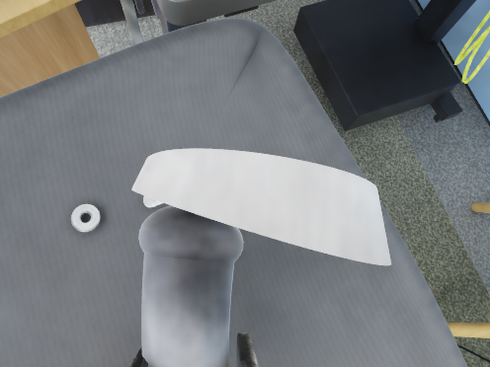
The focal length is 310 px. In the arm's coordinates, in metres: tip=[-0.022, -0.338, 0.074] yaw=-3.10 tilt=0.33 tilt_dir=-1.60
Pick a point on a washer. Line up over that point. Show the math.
Washer: pixel (88, 208)
Where the gripper would land: (203, 334)
Error right in the picture ≈ -0.080 m
Error up in the picture ≈ 0.083 m
Picture right, in the arm's axes = (cos(yaw), sin(yaw)) = (cos(-3.10), sin(-3.10)) = (-0.999, -0.042)
Picture up, in the arm's axes = (-sin(yaw), cos(yaw)) = (0.042, -0.999)
Move = error right × picture right + error up × picture up = -0.080 × (-0.999, -0.042) + 0.083 × (0.042, -0.999) = (0.083, -0.080) m
New position = tip + move = (-0.022, -0.338) + (0.083, -0.080) = (0.061, -0.418) m
Length of the move = √(0.083² + (-0.080)²) = 0.115 m
Lined up already (within 0.02 m)? 0.115 ≥ 0.02, so no
